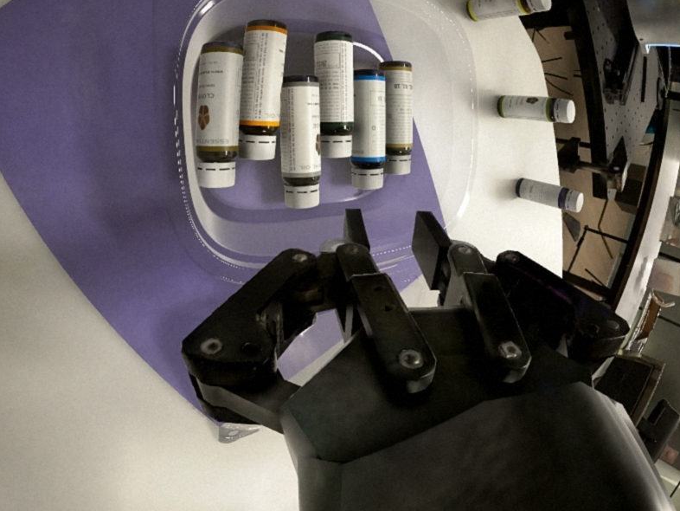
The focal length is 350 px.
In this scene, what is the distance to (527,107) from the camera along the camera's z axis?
10.76 inches

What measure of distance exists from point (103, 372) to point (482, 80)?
1.292 feet

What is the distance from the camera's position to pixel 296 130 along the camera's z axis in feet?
0.615

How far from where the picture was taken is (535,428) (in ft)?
0.127

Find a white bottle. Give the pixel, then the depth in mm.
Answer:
(301,116), 185 mm

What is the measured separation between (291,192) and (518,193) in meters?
0.275

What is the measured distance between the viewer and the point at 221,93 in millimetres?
158

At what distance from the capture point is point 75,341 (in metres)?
0.180

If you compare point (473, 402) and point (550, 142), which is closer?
point (473, 402)

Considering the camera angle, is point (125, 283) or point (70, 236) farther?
point (125, 283)

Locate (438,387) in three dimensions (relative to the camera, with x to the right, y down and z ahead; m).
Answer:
(0.022, 0.030, 0.075)

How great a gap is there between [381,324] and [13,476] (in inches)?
13.87

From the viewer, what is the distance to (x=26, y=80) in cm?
11.9

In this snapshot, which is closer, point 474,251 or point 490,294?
point 490,294

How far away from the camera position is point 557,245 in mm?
467

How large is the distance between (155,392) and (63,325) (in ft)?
0.273

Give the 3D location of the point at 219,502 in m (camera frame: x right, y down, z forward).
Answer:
(-0.122, 0.259, 0.291)

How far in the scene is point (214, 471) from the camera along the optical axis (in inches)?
10.75
